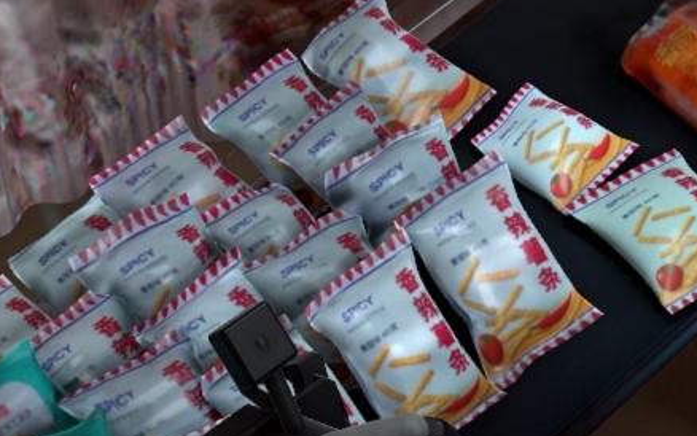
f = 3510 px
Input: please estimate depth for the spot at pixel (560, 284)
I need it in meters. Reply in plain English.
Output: The spot at pixel (560, 284) has a depth from the camera of 2.65 metres.
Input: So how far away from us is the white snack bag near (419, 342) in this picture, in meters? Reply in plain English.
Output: From the lens, the white snack bag near (419, 342) is about 2.57 metres away.
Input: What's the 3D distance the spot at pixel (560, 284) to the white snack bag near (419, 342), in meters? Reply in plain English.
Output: The spot at pixel (560, 284) and the white snack bag near (419, 342) are 0.14 metres apart.
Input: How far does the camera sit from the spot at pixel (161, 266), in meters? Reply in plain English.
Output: Judging by eye, the spot at pixel (161, 266) is 2.61 metres from the camera.
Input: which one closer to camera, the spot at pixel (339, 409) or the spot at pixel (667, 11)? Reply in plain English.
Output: Depth-wise, of the spot at pixel (339, 409) and the spot at pixel (667, 11), the nearer is the spot at pixel (339, 409).
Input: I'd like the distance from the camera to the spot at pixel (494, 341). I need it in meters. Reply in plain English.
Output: From the lens, the spot at pixel (494, 341) is about 2.63 metres away.
